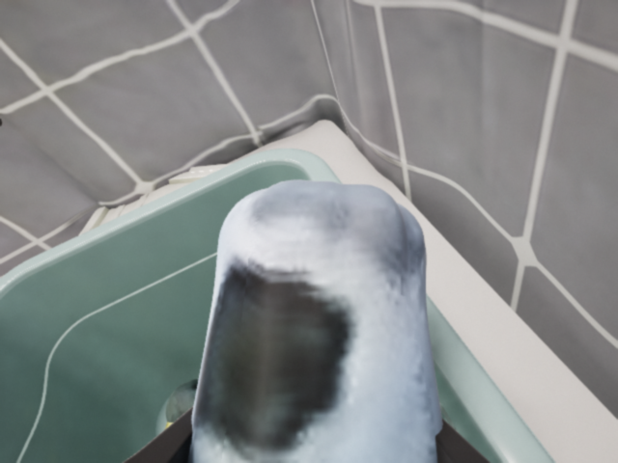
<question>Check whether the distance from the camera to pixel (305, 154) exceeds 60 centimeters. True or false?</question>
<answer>False</answer>
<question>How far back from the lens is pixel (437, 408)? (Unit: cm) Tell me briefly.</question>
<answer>The camera sees pixel (437, 408) at a depth of 8.7 centimeters.</answer>
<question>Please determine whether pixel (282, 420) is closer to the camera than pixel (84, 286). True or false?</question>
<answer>True</answer>
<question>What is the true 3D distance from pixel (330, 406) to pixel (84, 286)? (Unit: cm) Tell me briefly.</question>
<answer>In the real scene, pixel (330, 406) and pixel (84, 286) are separated by 23.7 centimeters, point to point.</answer>
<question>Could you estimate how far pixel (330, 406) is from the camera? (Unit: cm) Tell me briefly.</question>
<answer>The depth of pixel (330, 406) is 7.5 centimeters.</answer>
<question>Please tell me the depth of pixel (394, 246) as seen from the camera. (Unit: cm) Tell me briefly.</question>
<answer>Relative to the camera, pixel (394, 246) sits at a depth of 8.6 centimeters.</answer>
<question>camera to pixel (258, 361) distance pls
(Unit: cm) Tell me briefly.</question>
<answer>Pixel (258, 361) is at a depth of 7.8 centimeters.</answer>
